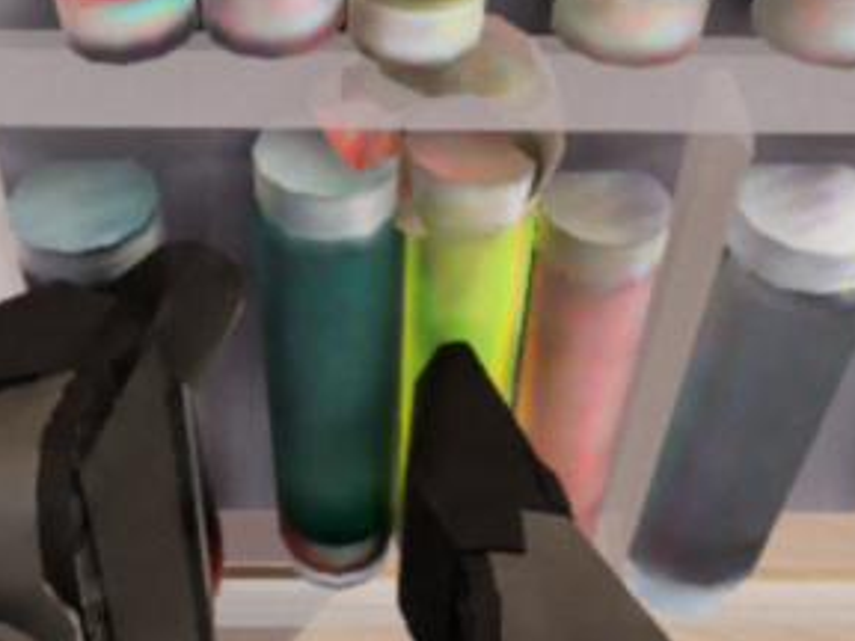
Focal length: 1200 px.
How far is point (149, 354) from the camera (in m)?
0.097
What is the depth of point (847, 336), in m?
0.122
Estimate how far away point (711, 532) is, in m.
0.147
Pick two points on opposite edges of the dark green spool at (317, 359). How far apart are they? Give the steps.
Real size ≈ 1.5 cm
Endpoints: (264, 359), (400, 359)
Size in pixels = 400 − 264 = 136 px
